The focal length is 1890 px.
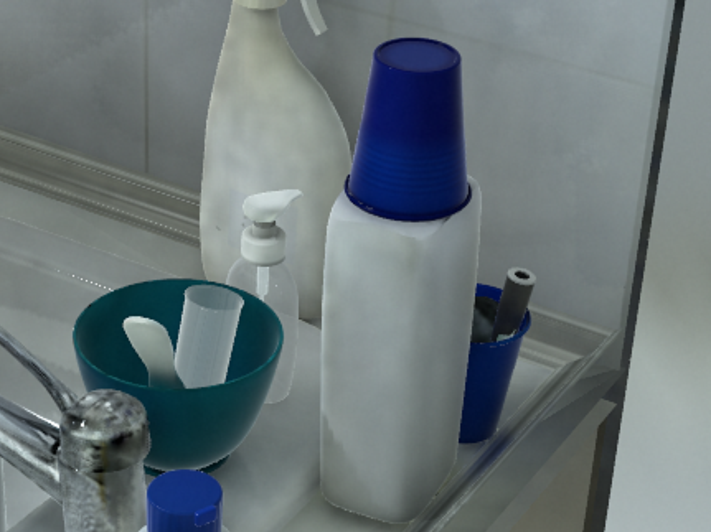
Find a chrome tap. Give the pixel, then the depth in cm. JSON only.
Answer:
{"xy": [89, 424], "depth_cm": 99.4}

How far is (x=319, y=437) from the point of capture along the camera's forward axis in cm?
116.3

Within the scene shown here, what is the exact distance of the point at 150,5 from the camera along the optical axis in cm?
135.8

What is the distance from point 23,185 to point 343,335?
485 mm

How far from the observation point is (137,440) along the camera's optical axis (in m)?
1.002

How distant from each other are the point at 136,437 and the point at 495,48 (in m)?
0.384

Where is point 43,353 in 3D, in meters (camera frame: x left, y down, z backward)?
(0.222, 0.062, -1.337)

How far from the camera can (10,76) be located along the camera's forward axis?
4.787ft

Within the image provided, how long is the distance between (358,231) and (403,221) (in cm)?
2.5

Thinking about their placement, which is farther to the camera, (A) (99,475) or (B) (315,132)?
(B) (315,132)

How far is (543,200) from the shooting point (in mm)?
1255

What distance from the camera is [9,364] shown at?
1.346m

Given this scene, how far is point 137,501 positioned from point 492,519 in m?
0.227

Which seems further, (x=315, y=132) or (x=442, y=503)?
(x=315, y=132)

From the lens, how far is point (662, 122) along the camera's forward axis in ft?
3.911

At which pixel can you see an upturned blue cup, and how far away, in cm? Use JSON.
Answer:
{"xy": [411, 119], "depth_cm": 100.0}

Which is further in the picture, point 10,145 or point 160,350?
point 10,145

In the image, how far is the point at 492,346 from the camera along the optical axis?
1144 mm

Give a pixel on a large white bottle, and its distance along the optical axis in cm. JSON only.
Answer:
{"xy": [370, 261], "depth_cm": 102.9}

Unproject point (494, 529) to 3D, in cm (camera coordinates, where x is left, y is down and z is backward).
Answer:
(-8.6, 16.4, -117.1)
